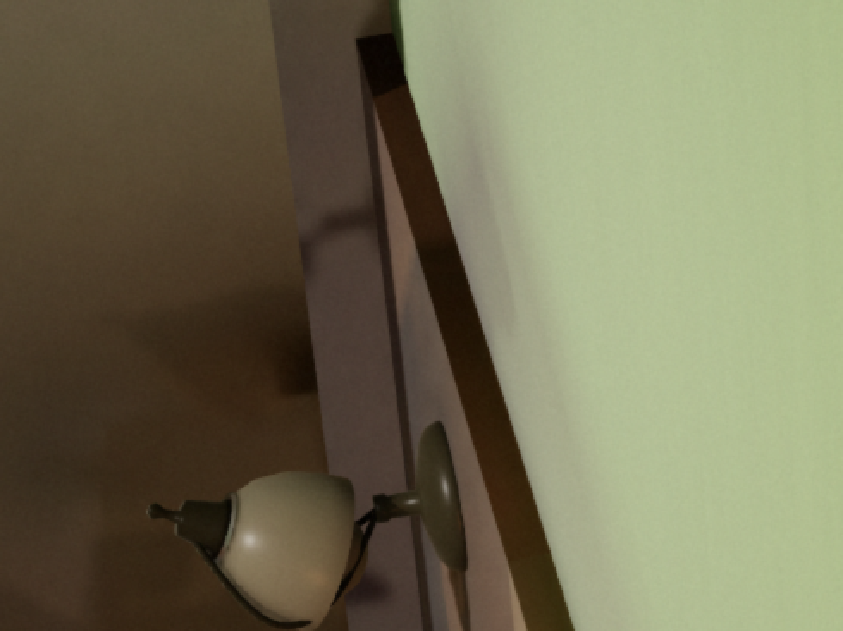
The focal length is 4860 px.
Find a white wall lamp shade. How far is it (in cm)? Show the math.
Position in the image: (312, 535)
Opposite edges: (219, 581), (323, 472)
Size in pixels = sqrt((323 - 219)^2 + (581 - 472)^2) = 151 px
Actual size: about 10.6 cm
Depth = focal length * actual size / size in pixels = 4860 * 10.6 / 151 = 341.2 cm
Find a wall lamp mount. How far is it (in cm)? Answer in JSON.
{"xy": [432, 509], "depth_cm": 337.9}
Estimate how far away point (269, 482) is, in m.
3.386
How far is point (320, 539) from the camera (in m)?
3.359
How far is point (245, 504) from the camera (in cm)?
337.4
